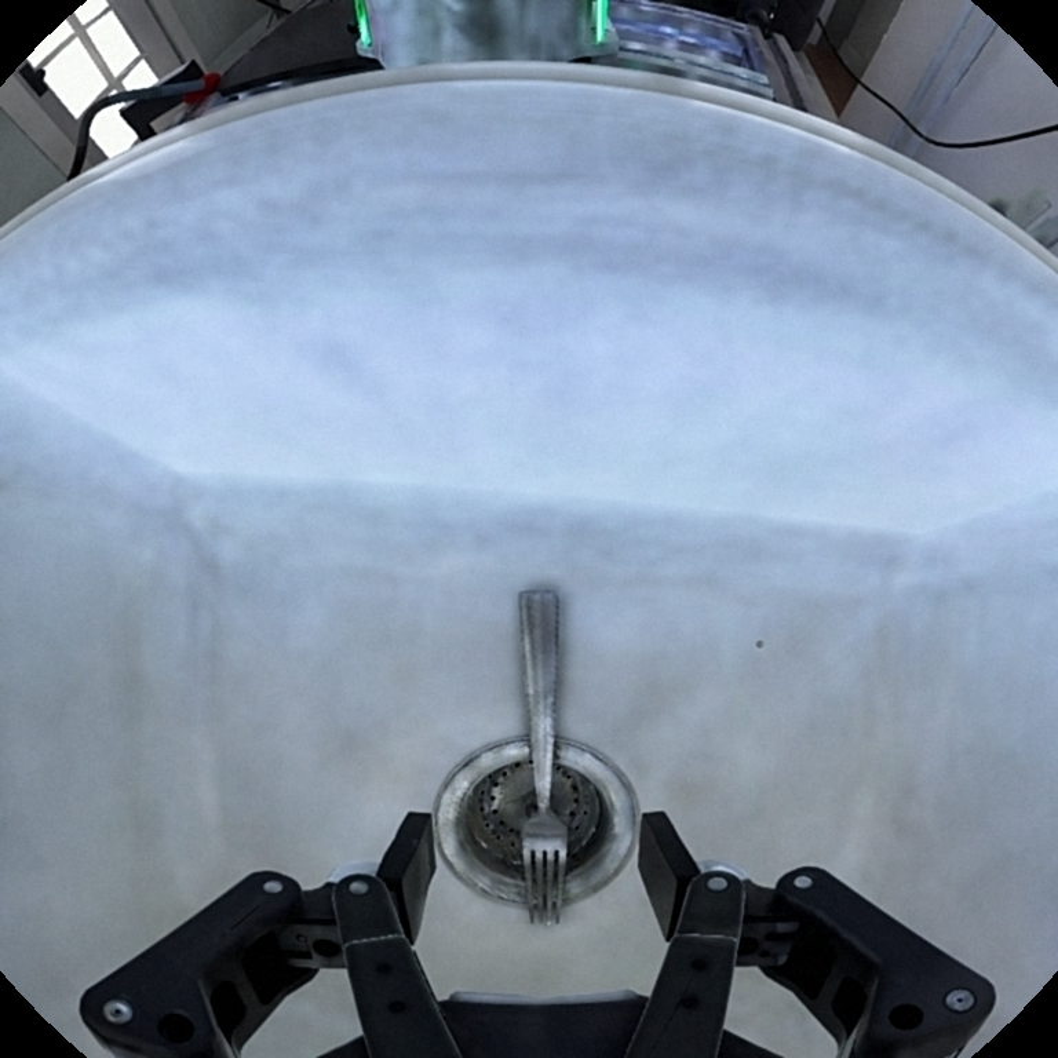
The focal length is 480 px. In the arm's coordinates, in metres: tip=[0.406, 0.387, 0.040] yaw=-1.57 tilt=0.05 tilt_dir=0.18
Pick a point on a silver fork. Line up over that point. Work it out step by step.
Silver fork: pixel (536, 608)
Spot straight below the gripper: (535, 736)
Error right in the image: about 0.001 m
Error up in the image: about 0.069 m
Image right, in the arm's axes = (cos(yaw), sin(yaw)) = (cos(-1.57), sin(-1.57)) = (0.001, -1.000)
Image up, in the arm's axes = (-sin(yaw), cos(yaw)) = (1.000, 0.001)
Move = error right * image right + error up * image up = 0.001 * (0.001, -1.000) + 0.069 * (1.000, 0.001) = (0.069, -0.001) m
Goal = tip + move = (0.406, 0.387) + (0.069, -0.001) = (0.475, 0.386) m
Length of the move = sqrt(0.069^2 + (-0.001)^2) = 0.069 m
Lined up to begin with (within 0.02 m)? 0.069 >= 0.02, so no
